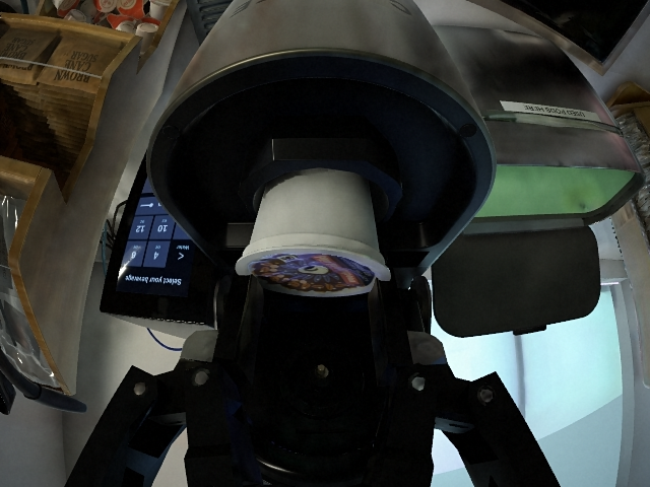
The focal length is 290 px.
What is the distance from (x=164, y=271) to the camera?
0.154 metres

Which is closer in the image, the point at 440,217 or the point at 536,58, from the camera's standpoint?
the point at 440,217

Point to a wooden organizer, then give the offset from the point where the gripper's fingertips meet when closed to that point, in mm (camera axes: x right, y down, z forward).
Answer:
[43, 254], offset (-155, -7, 3)

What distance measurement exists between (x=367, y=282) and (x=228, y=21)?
0.317 ft

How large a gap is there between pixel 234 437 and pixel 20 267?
0.429 feet

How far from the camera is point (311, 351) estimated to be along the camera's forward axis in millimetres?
134

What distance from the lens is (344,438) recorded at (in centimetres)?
10.5

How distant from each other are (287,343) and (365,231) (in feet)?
0.271

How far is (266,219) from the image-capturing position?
0.281ft

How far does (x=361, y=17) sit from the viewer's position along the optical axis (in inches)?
2.17

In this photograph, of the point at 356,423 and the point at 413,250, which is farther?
the point at 413,250

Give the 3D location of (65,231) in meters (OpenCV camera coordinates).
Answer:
(-0.175, -0.008, 0.144)

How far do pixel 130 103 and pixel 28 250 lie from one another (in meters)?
0.184

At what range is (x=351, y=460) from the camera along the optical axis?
3.55 inches

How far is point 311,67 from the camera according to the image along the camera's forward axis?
5.1cm

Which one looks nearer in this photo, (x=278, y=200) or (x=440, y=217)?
(x=278, y=200)

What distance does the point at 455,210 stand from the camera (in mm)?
105

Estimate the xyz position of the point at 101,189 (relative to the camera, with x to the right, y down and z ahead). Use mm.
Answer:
(-204, -49, 211)
